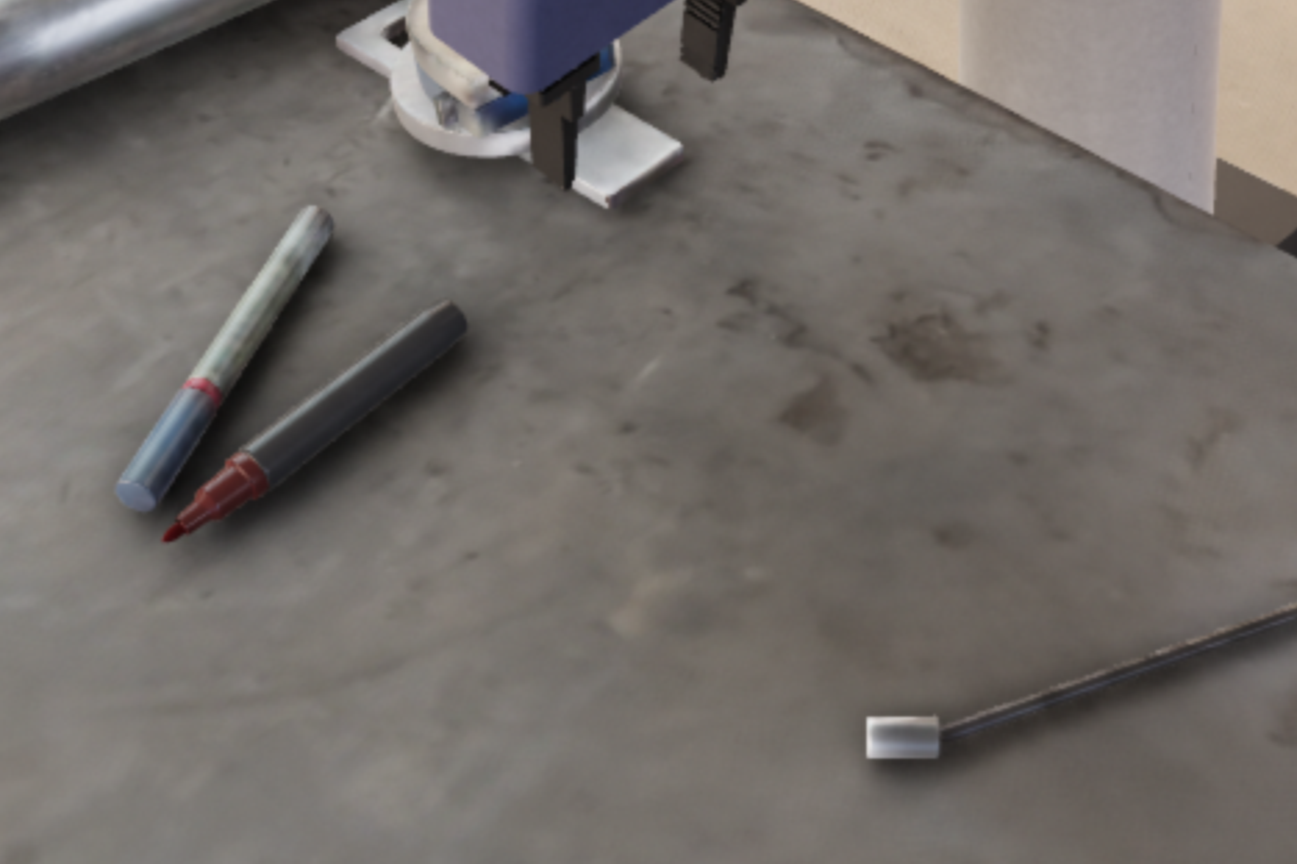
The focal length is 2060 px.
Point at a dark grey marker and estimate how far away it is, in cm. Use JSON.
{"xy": [437, 326], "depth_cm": 67.3}
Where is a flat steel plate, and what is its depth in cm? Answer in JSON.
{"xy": [609, 154], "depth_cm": 74.9}
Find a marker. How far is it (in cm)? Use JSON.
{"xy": [229, 354], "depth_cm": 67.3}
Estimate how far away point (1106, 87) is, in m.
1.24
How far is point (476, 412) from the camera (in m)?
0.66
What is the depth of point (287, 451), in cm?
63.6
